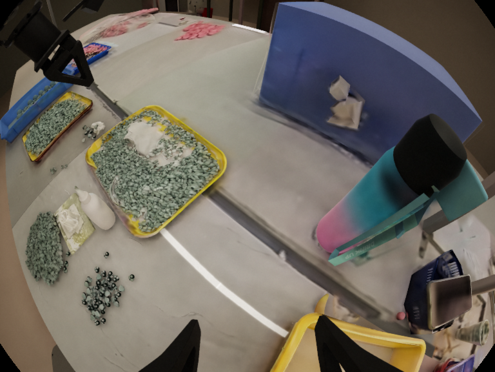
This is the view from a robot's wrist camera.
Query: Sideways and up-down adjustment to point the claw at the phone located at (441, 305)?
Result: Right 29.6 centimeters / down 12.9 centimeters.
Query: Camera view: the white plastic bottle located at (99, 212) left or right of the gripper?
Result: Left.
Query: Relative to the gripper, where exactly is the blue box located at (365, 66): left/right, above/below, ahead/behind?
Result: Right 19.6 centimeters / up 21.7 centimeters / forward 24.7 centimeters.
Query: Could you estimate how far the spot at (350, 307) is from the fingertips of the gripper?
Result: 24.8 centimeters.
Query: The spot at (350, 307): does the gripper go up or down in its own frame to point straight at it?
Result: Down.
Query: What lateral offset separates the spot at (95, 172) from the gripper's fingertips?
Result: Left 30.1 centimeters.
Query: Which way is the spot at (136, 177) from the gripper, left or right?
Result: Left.
